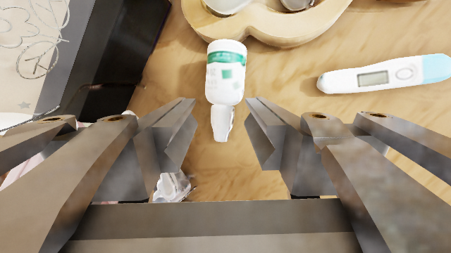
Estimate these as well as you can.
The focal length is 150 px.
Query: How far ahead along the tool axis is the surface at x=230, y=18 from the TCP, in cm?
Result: 3.3 cm.
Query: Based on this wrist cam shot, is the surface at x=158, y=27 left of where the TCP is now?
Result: Yes.
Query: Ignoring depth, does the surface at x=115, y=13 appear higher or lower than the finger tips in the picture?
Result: Higher.
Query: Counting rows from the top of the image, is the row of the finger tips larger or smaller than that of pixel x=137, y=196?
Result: Smaller.
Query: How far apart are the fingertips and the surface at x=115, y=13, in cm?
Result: 10.9 cm.
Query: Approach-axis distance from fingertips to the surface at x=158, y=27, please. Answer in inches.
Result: 2.6 in.
